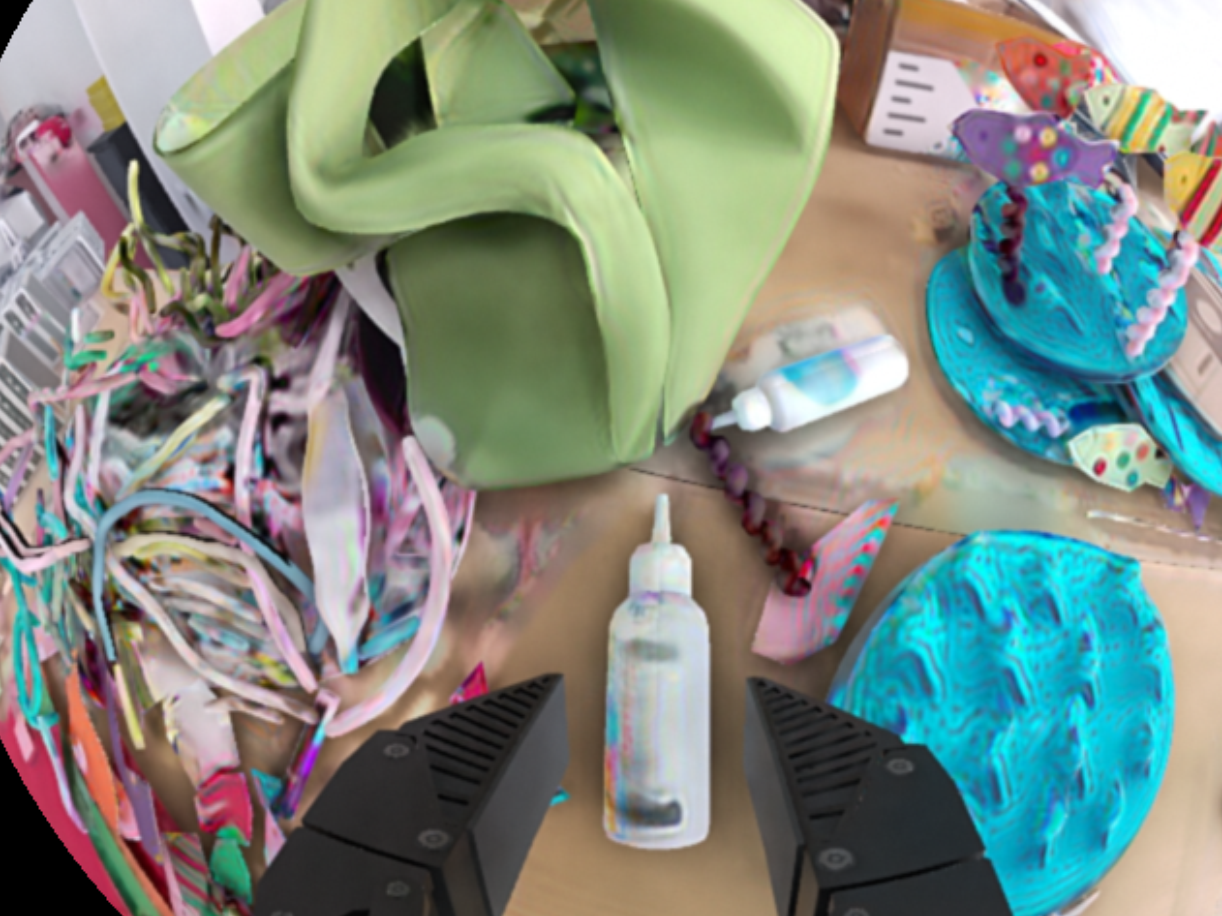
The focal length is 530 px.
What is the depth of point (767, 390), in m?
0.196
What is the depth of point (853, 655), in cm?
14.0
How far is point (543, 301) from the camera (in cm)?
12.9
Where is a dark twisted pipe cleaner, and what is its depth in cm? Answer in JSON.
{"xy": [698, 434], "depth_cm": 18.6}
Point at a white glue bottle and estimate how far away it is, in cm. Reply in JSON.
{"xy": [667, 694], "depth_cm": 13.0}
